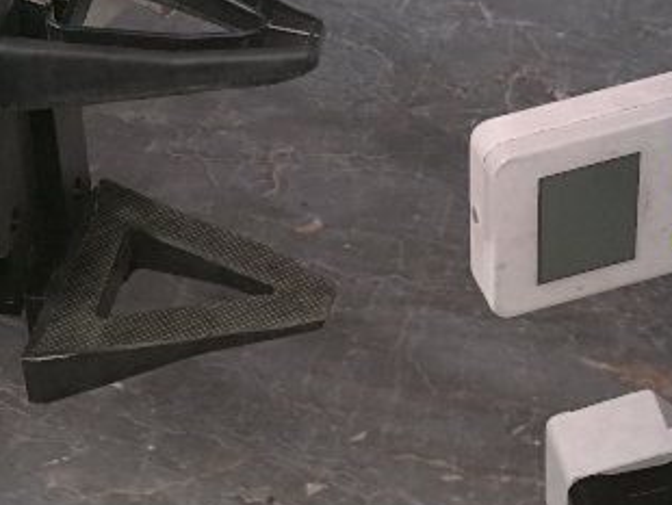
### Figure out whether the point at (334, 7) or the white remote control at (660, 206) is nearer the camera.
Going with the white remote control at (660, 206).

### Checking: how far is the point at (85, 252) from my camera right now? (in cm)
I'd say 75.1 cm.

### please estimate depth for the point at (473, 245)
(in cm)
Around 70.4 cm.

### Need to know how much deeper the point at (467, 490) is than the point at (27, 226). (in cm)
About 11.4 cm.

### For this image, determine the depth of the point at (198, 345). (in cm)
Roughly 73.0 cm.

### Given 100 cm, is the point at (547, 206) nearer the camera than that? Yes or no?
Yes.

